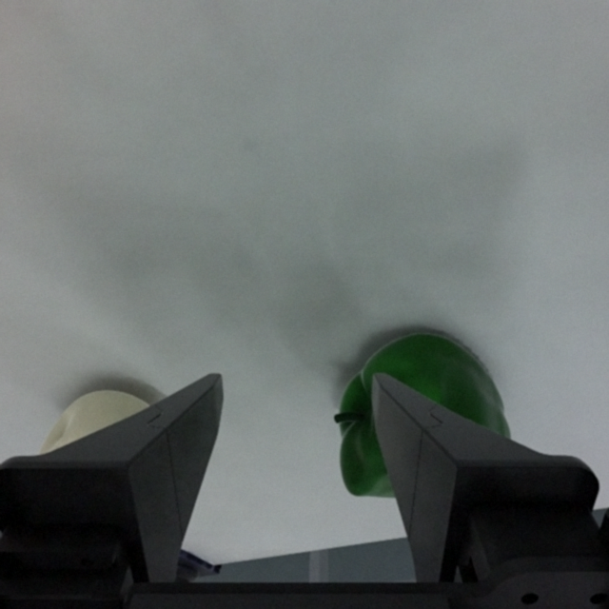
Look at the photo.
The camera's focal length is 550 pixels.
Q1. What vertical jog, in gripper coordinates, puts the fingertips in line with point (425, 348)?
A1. It's 37 mm down in the gripper's frame.

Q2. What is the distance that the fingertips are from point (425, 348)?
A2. Close to 109 mm.

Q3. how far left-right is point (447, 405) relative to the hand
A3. 69 mm right, more or less.

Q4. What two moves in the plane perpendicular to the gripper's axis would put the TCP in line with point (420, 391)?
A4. Move 56 mm right and 46 mm down.

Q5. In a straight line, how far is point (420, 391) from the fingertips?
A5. Approximately 93 mm.

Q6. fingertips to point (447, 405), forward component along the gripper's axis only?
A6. 57 mm in the pointing direction.

